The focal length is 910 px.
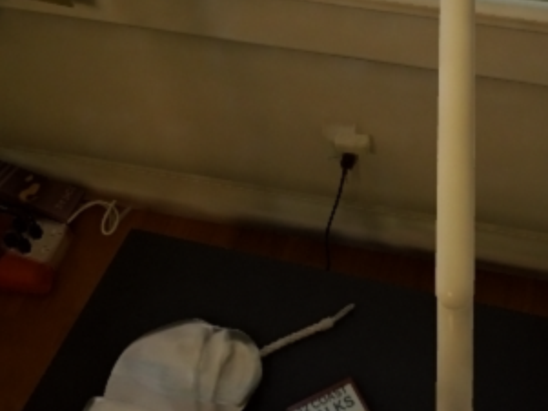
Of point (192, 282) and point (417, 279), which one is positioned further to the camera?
point (417, 279)

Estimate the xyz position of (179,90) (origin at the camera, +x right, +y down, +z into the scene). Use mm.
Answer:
(-181, -226, 1850)

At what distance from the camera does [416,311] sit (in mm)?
1385

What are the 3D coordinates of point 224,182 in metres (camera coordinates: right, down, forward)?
(-0.103, -0.049, 2.028)

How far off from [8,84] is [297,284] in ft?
2.946

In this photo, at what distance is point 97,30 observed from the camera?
5.888 feet

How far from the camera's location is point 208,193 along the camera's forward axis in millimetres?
2068

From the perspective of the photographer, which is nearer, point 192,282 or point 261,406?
point 261,406

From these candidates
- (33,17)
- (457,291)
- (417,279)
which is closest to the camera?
(457,291)

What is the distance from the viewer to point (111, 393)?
133.0 centimetres

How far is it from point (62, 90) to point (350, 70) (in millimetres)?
655

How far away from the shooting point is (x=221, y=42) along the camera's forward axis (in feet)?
5.591

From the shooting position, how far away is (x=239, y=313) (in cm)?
143.9

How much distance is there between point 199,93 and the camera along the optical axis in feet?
6.029

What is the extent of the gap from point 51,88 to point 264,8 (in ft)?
2.156

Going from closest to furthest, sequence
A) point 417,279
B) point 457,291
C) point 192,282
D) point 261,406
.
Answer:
point 457,291
point 261,406
point 192,282
point 417,279

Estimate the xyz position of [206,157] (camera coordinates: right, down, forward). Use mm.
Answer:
(-139, -102, 1994)

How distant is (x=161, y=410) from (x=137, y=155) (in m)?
0.887

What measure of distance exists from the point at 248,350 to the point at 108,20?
665mm

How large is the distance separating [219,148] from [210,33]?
0.400 meters

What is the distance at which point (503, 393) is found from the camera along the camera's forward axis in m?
1.273

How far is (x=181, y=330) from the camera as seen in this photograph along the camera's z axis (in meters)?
1.371
